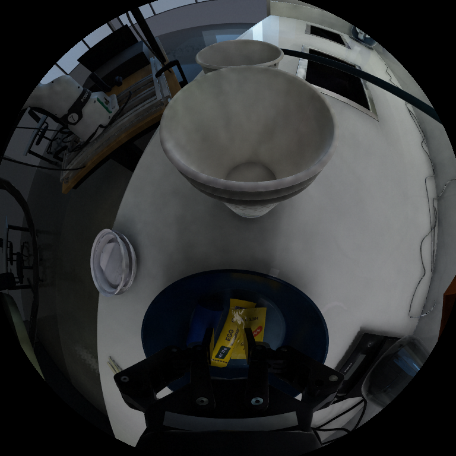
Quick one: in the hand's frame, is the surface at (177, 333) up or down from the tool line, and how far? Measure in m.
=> Down: 0.011 m
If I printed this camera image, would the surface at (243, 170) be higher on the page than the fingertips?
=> Yep
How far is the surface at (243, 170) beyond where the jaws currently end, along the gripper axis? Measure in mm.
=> 6 mm
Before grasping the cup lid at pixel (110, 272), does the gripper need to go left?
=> Yep
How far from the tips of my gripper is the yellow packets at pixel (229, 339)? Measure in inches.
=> 1.1 in
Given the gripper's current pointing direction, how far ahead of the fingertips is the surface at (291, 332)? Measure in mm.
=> 6 mm
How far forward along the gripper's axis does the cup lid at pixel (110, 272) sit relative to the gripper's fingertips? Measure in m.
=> 0.038 m
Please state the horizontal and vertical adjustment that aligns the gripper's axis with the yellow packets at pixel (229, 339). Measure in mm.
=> Right: 1 mm, down: 18 mm
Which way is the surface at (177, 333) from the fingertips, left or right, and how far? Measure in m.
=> Left: 0.060 m
